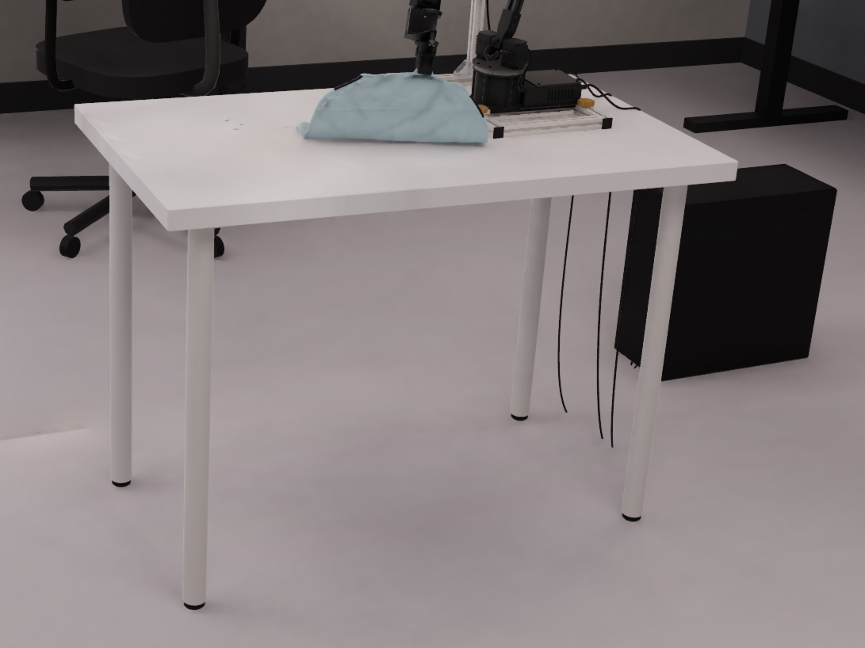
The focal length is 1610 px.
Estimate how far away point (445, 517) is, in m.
3.00
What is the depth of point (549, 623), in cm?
269.8
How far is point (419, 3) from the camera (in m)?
2.65
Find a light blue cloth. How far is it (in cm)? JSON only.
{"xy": [406, 94], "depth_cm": 266.2}
